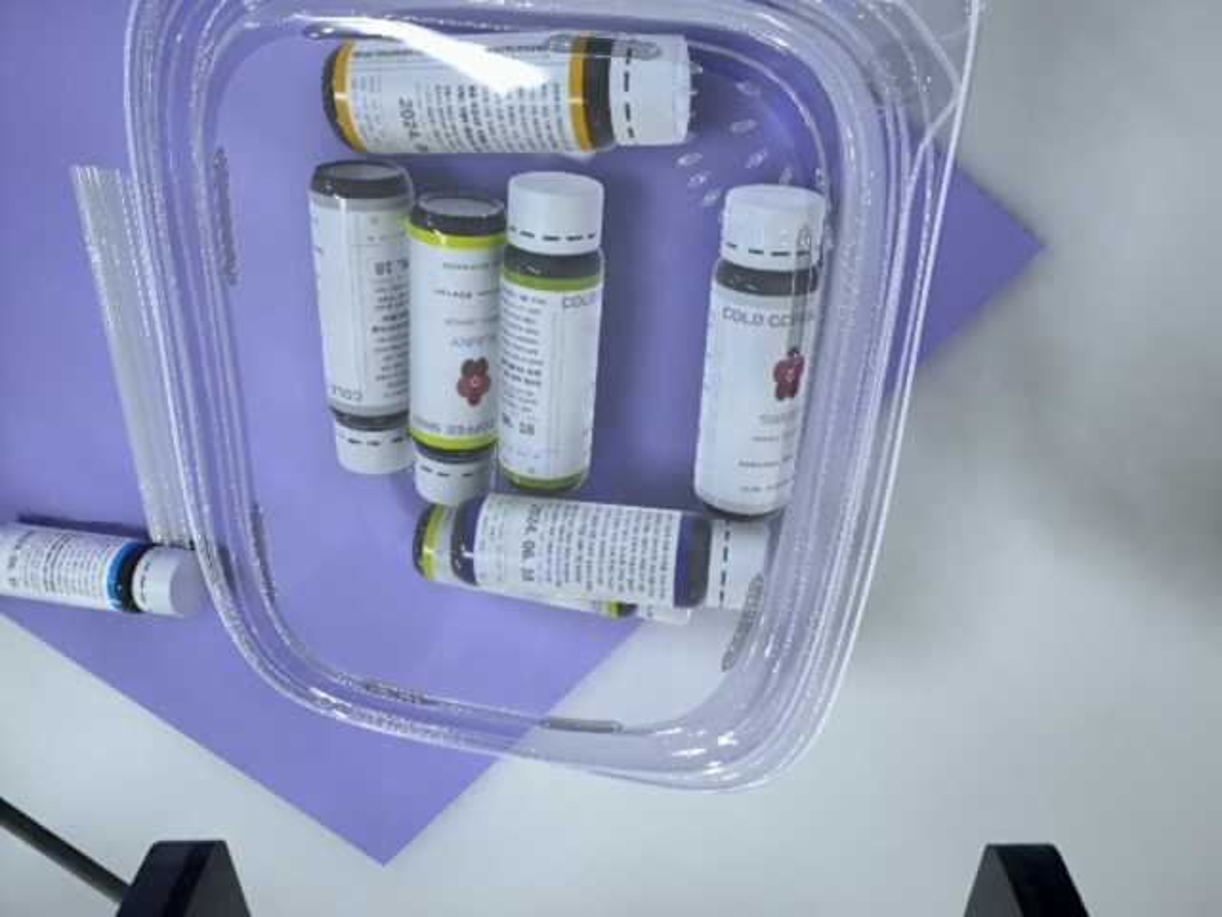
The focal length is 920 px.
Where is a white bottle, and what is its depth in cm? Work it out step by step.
Position in the image: (62, 575)
Edge pixels: (71, 605), (81, 531)
Span in pixels = √((81 − 71)² + (605 − 531)²) = 75 px
True span ≈ 2.4 cm
Distance from the camera = focal length × true span / span in pixels = 920 × 2.4 / 75 = 29.4 cm
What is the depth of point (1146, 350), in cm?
21.3
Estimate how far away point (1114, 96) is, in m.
0.191
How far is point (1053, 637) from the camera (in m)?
0.254
